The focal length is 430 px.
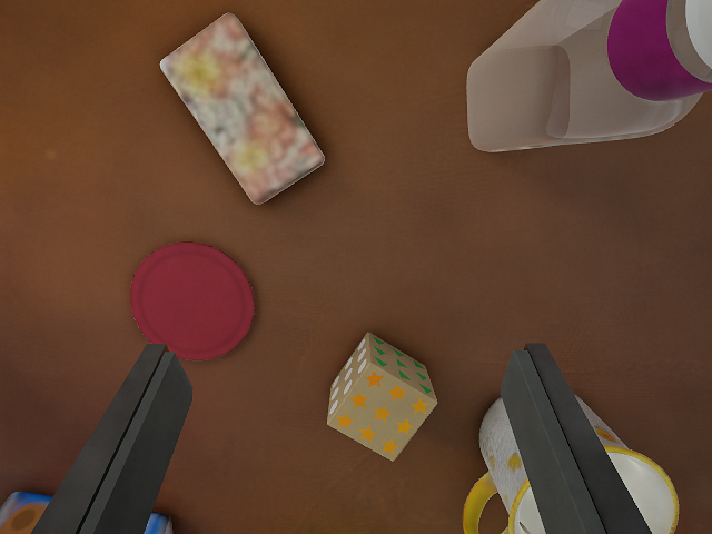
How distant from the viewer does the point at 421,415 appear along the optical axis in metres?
0.278

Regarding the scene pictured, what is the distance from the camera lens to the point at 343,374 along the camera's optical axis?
0.314 metres

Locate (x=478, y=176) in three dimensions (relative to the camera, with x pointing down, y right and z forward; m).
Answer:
(-0.062, 0.085, 0.296)

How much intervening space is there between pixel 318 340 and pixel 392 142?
153 mm

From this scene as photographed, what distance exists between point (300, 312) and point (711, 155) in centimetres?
30.4

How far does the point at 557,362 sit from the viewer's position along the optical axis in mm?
327

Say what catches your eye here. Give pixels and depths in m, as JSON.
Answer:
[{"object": "red round coaster", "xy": [170, 290], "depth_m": 0.311}, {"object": "puzzle cube", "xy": [396, 403], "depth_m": 0.276}, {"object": "small patterned box", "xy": [279, 158], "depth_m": 0.274}]

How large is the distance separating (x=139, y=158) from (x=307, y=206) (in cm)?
11.8

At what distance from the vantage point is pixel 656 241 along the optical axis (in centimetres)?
30.6

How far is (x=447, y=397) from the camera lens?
0.333 meters

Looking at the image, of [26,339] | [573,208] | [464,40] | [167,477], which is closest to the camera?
[464,40]

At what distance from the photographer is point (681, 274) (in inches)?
12.25

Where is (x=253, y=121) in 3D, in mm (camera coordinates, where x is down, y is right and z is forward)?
(-91, -64, 269)

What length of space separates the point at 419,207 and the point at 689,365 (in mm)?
241

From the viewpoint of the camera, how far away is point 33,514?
33.7cm

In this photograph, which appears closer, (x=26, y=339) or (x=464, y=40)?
(x=464, y=40)

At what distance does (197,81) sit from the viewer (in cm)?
26.4

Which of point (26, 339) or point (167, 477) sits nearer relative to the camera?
point (26, 339)
